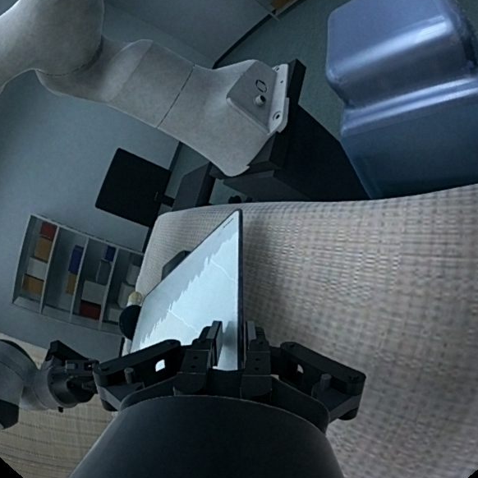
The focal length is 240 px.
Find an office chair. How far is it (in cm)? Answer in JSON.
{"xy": [130, 175], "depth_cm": 150.5}
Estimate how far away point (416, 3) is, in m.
0.168
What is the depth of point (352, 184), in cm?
46.5
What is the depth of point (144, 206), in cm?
155.0
